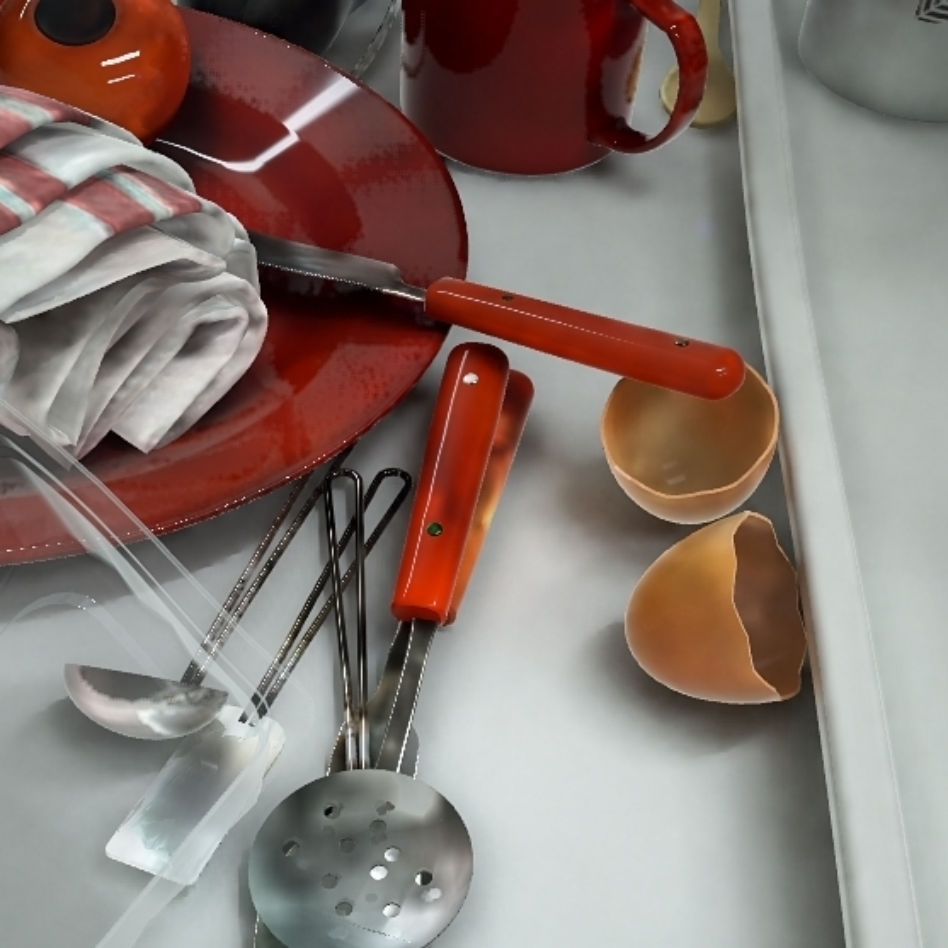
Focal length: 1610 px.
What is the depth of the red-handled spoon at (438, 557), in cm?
37.6
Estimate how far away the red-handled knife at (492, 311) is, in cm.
44.5
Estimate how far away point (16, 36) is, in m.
0.474
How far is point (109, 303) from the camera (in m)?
0.384
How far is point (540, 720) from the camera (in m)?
0.379
